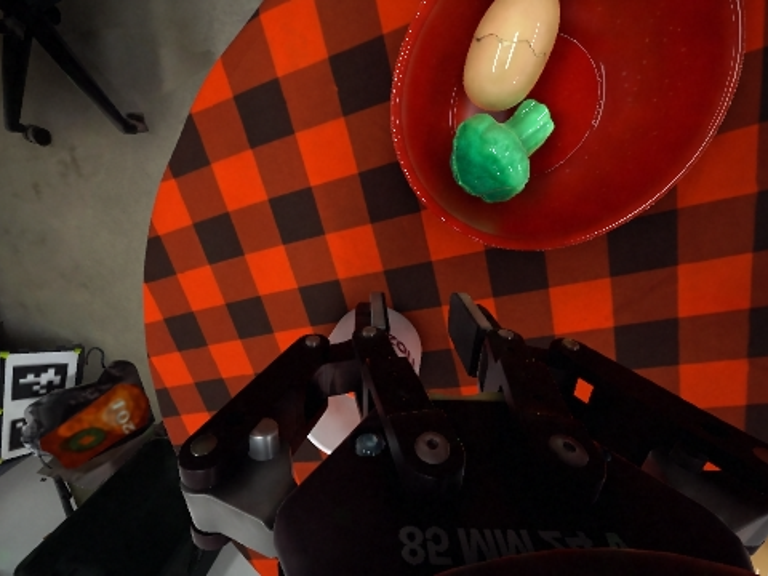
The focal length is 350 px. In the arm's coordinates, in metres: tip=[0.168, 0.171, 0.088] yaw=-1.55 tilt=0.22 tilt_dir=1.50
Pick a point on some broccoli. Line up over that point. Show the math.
Broccoli: at (496, 180)
Going straight down, the gripper lands at: (426, 250)
Gap right in the image ≈ 0.038 m
Gap up in the image ≈ 0.058 m
Image right, in the arm's axes = (cos(yaw), sin(yaw)) = (cos(-1.55), sin(-1.55)) = (0.021, -1.000)
Image up, in the arm's axes = (-sin(yaw), cos(yaw)) = (1.000, 0.021)
Move = gap right · image right + gap up · image up = 0.038 · (0.021, -1.000) + 0.058 · (1.000, 0.021) = (0.059, -0.037) m
New position = tip + move = (0.168, 0.171) + (0.059, -0.037) = (0.227, 0.134) m
Length of the move = √(0.059² + (-0.037)²) = 0.070 m
Lined up before moving (within 0.02 m)? 0.070 ≥ 0.02, so no
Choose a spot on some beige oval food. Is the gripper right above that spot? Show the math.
Beige oval food: at (504, 21)
Going straight down, the gripper lands at: (426, 250)
Gap right in the image ≈ 0.029 m
Gap up in the image ≈ 0.138 m
Image right, in the arm's axes = (cos(yaw), sin(yaw)) = (cos(-1.55), sin(-1.55)) = (0.021, -1.000)
Image up, in the arm's axes = (-sin(yaw), cos(yaw)) = (1.000, 0.021)
Move = gap right · image right + gap up · image up = 0.029 · (0.021, -1.000) + 0.138 · (1.000, 0.021) = (0.139, -0.026) m
New position = tip + move = (0.168, 0.171) + (0.139, -0.026) = (0.307, 0.145) m
Length of the move = √(0.139² + (-0.026)²) = 0.141 m
Lined up (within 0.02 m)? 0.141 ≥ 0.02, so no
